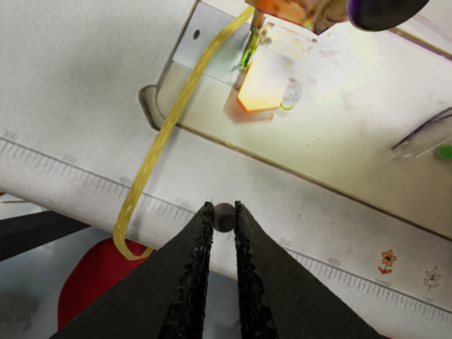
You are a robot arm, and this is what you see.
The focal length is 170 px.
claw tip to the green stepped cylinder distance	0.22 m.
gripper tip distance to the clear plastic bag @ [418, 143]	0.21 m.
